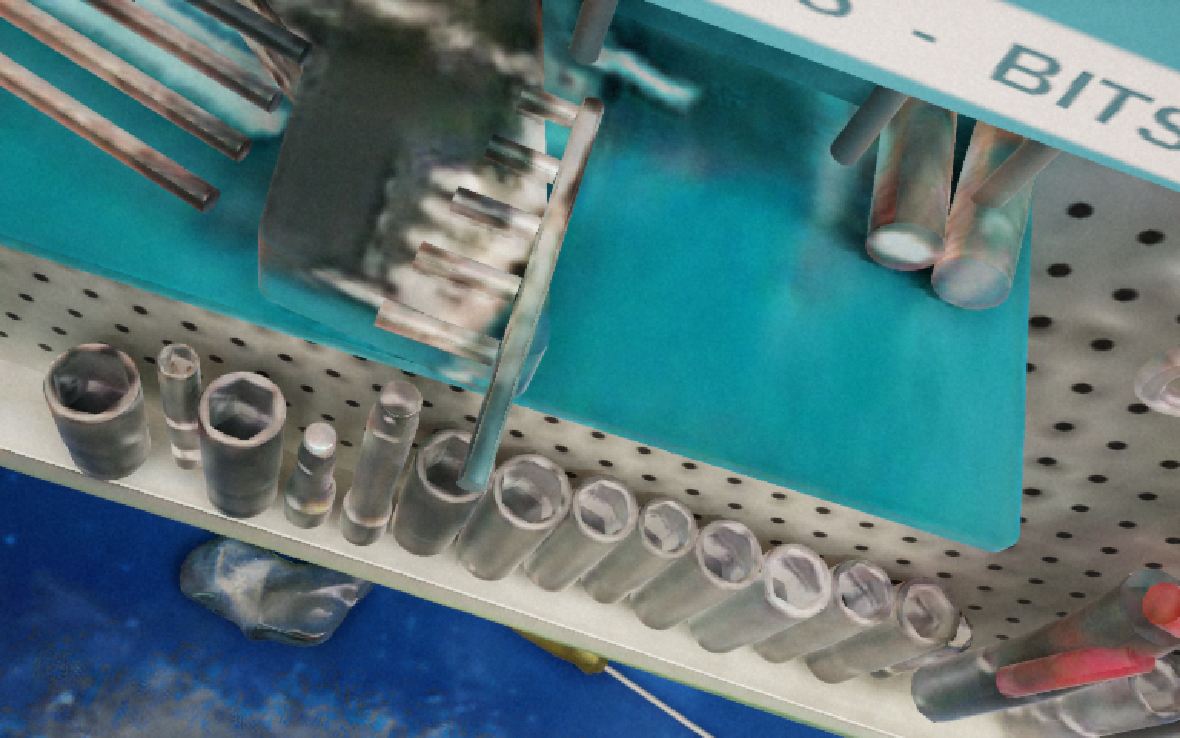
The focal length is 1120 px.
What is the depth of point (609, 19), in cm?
16.3
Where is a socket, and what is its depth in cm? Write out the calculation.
Location: (251, 409)
Endpoints: (199, 445), (282, 445)
Span in the image = 282 − 199 = 83 px
Physical span ≈ 2.4 cm
Distance = focal length × physical span ÷ span in the image = 1120 × 2.4 ÷ 83 = 32.4 cm
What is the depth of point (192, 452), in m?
0.384
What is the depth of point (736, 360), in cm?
16.6
